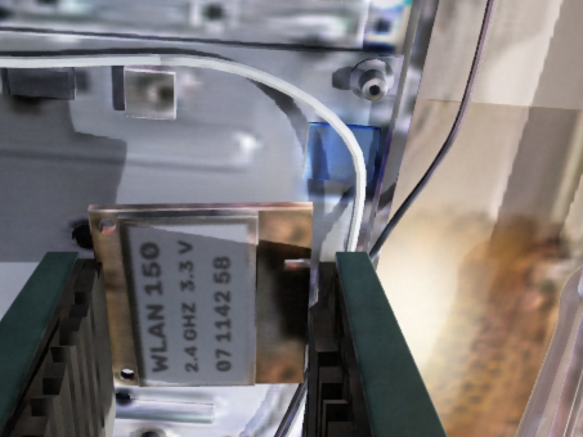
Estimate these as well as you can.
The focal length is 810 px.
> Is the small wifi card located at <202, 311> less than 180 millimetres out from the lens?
yes
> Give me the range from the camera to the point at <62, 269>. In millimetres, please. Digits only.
95
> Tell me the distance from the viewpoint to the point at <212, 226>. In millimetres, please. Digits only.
94
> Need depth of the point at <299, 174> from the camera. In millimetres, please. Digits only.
125
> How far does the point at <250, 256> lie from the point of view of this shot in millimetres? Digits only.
97
